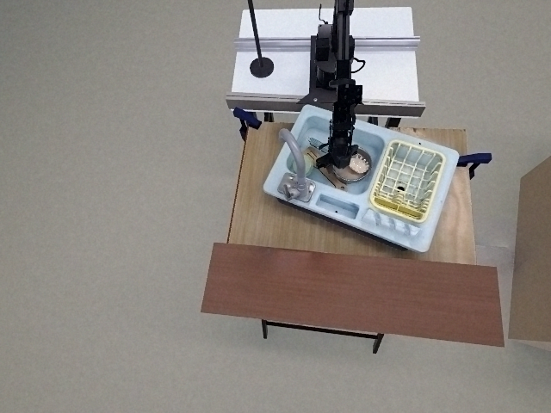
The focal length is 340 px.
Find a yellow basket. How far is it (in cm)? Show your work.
Pixel: (402, 208)
Edges: (378, 171), (436, 190)
Span in pixels = √((436 - 378)² + (190 - 171)²) = 61 px
Physical span ≈ 13.4 cm
Distance = focal length × physical span / span in pixels = 340 × 13.4 / 61 = 74.7 cm
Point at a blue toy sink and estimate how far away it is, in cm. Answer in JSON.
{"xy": [283, 177], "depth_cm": 81.0}
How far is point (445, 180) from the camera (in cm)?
77.8
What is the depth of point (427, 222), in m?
0.748
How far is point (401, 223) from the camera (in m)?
0.733
